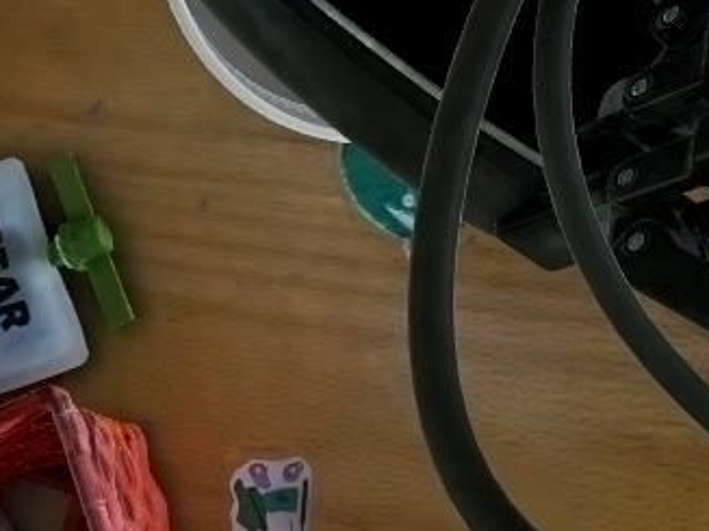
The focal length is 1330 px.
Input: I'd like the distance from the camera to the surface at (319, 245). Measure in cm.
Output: 48.7 centimeters
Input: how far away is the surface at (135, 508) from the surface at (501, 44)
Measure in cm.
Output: 32.6 centimeters
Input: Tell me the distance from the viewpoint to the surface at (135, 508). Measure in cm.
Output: 44.5 centimeters
